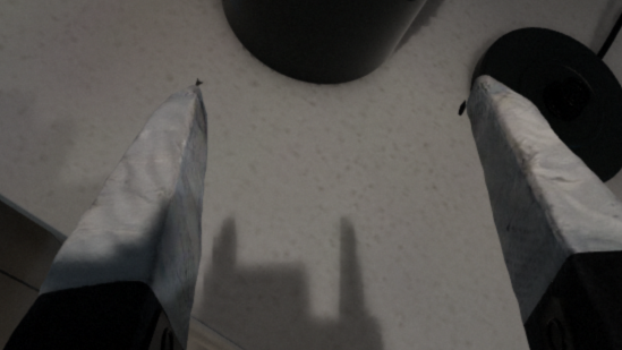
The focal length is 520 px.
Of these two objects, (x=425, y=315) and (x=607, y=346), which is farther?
(x=425, y=315)

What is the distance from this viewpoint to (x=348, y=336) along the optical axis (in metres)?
0.325

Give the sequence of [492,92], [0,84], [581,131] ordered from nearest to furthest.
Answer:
1. [492,92]
2. [0,84]
3. [581,131]

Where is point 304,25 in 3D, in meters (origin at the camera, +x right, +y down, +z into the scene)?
(-0.004, -0.091, 0.317)

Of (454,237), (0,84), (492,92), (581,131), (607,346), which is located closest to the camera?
(607,346)

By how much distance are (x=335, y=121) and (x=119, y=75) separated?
149 mm

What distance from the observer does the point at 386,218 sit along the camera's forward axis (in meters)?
0.358

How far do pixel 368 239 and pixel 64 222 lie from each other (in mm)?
189

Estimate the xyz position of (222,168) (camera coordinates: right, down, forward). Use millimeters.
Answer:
(-57, -4, 340)

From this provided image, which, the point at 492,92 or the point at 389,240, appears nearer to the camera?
the point at 492,92

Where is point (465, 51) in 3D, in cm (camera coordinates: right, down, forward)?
(12.5, -10.0, 42.3)

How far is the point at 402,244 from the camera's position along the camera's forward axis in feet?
1.163

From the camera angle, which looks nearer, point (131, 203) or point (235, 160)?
point (131, 203)

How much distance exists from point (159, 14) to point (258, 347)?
23.4 centimetres

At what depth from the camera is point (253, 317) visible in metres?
0.314

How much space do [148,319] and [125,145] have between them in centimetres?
27.6

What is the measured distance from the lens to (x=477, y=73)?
15.93 inches

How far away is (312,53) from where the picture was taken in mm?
341

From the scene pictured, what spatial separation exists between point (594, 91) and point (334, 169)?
228mm

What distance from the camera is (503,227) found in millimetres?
99

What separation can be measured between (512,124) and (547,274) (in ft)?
0.109

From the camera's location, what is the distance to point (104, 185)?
3.57 inches

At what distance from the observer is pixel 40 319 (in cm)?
6.9
